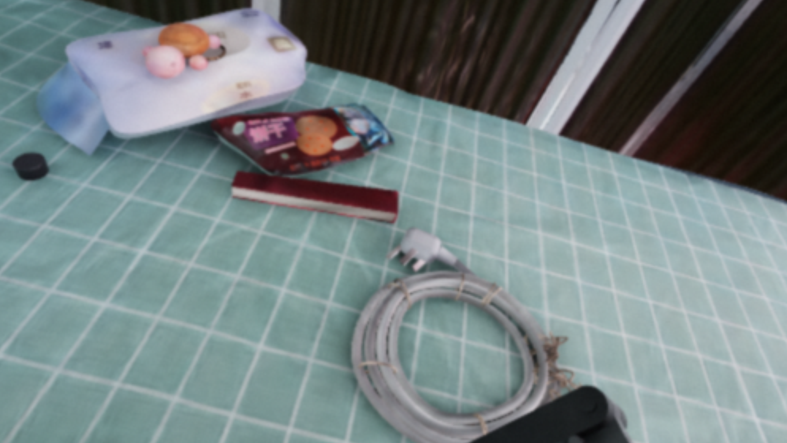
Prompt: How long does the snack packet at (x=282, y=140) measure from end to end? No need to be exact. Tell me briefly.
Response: It's about 17cm long.

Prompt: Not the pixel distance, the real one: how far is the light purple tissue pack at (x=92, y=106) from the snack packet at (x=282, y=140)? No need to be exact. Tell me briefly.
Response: Looks like 17cm.

